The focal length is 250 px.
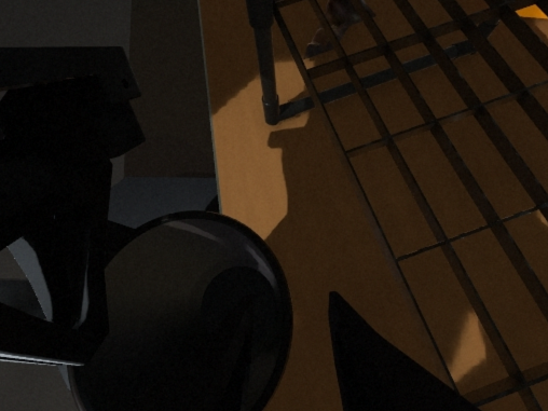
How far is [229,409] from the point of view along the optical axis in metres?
0.081

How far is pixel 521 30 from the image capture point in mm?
143

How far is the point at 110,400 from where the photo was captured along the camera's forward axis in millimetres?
107

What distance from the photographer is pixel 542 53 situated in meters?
0.137

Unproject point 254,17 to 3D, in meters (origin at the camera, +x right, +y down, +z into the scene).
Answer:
(-0.013, -0.132, 0.175)

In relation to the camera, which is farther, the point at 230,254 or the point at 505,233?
the point at 230,254

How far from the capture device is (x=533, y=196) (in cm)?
11.8

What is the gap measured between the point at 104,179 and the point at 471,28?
21.5 centimetres

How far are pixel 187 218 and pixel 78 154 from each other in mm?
49

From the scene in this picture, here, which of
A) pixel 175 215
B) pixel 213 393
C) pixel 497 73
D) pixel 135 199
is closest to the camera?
pixel 213 393

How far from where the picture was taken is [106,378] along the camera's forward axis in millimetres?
113

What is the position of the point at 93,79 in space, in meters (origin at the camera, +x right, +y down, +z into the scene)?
(-0.044, -0.031, 0.064)

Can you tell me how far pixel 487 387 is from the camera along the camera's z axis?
10.0 cm

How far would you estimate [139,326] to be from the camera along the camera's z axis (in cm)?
14.2

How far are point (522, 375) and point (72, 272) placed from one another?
178mm

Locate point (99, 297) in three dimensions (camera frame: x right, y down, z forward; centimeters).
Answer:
(-7.0, 3.7, 10.8)

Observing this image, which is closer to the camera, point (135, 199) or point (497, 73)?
point (497, 73)

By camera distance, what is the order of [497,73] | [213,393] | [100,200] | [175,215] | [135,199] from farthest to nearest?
[135,199]
[497,73]
[175,215]
[100,200]
[213,393]

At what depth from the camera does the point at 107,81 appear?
0.067 m

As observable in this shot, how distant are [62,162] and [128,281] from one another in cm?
7.4

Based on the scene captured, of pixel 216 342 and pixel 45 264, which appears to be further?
pixel 45 264

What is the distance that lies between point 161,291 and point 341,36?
35.1 cm

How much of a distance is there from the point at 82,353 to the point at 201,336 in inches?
3.62
